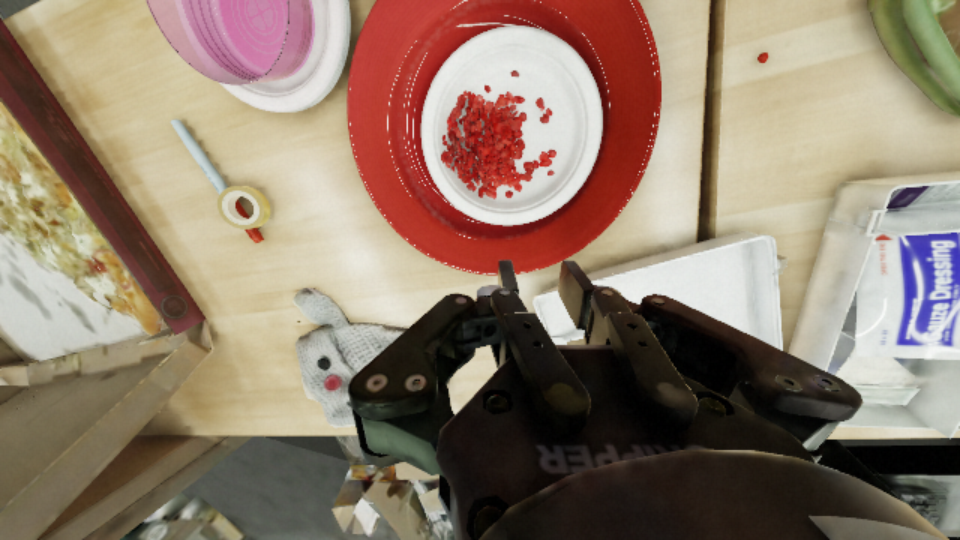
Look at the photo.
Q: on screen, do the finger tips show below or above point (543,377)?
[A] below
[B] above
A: B
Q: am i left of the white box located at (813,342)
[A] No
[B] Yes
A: B
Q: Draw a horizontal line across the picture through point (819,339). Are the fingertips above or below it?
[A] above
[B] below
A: A
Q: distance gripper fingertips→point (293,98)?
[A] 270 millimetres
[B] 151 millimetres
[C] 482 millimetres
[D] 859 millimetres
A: A
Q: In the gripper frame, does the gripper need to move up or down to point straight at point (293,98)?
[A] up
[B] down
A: A
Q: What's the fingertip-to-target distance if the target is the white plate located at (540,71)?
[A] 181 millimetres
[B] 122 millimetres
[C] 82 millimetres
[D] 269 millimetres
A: A
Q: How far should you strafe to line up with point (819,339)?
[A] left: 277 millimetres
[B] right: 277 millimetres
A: B
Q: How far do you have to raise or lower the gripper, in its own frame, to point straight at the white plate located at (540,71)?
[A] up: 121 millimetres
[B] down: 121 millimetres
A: A
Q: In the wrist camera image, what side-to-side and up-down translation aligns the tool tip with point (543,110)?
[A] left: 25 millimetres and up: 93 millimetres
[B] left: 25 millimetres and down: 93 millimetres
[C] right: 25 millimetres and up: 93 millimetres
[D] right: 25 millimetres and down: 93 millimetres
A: C
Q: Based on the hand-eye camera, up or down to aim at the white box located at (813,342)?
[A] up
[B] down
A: B
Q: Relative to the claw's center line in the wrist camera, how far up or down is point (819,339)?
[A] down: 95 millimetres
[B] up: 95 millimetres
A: A
